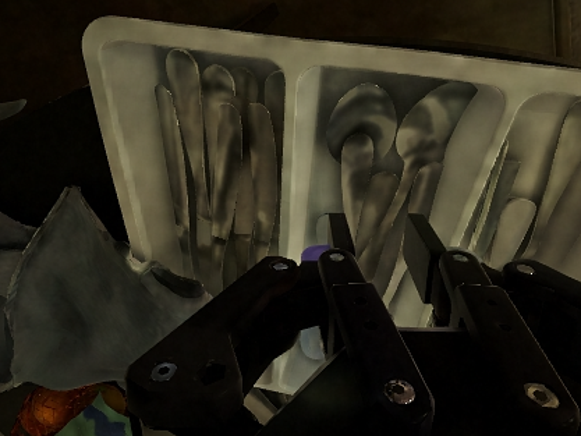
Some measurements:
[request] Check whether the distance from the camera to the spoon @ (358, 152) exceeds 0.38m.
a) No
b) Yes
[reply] a
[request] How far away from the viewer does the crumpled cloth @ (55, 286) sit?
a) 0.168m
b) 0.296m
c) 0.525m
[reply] b
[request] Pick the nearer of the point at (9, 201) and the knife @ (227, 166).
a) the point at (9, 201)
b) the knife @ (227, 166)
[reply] b
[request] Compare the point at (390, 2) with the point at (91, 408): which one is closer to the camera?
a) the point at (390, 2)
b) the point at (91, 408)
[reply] b
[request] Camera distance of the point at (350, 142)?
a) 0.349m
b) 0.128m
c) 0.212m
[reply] c
